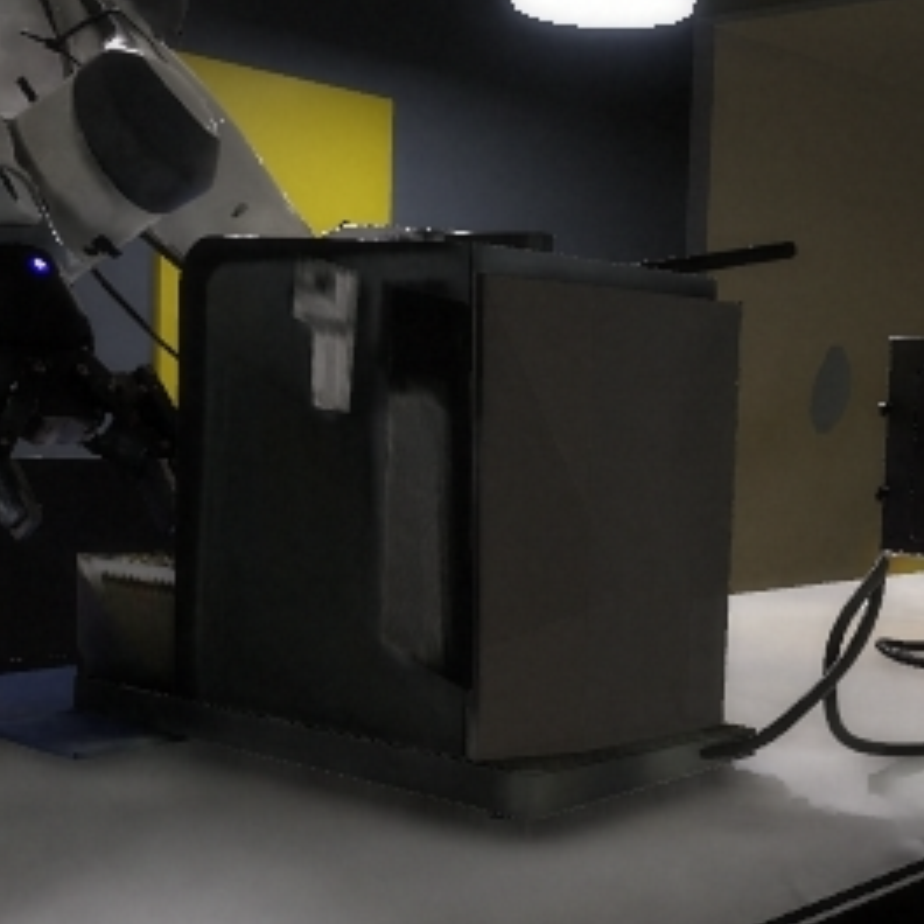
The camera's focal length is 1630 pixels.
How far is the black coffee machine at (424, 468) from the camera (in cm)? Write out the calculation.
Physical size ~ 23.3 cm
Opposite edges: (410, 790), (435, 228)
Size in the image = sqrt((435 - 410)**2 + (790 - 228)**2) = 563 px
Depth = focal length * physical size / size in the image = 1630 * 23.3 / 563 = 67.5 cm
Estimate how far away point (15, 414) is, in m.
0.83
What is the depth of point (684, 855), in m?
0.63
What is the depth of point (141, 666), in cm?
80.3
